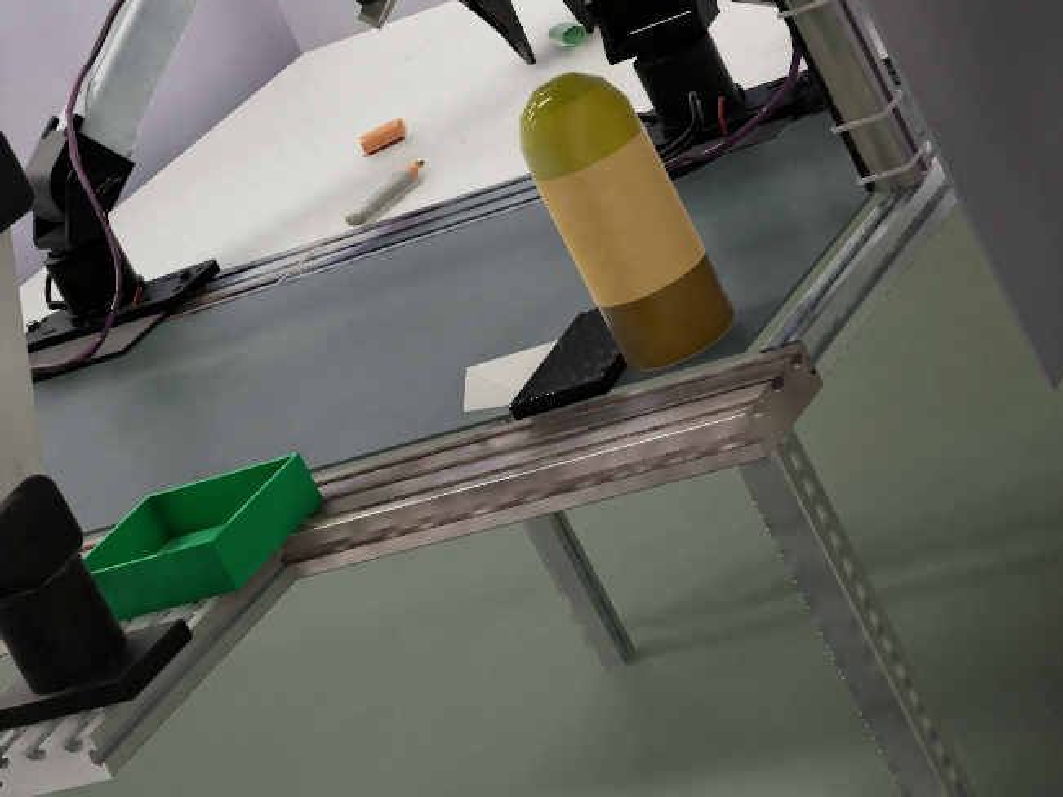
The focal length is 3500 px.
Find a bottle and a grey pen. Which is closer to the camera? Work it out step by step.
Bottle: at (640, 304), depth ~ 209.8 cm
Grey pen: at (371, 208), depth ~ 284.8 cm
Depths: 209.8 < 284.8
Answer: bottle
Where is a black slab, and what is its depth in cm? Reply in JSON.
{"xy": [595, 363], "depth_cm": 215.0}
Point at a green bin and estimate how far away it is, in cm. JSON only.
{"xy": [244, 523], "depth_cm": 213.7}
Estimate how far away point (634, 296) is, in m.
2.097
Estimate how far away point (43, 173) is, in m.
2.882
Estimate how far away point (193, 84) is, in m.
3.564
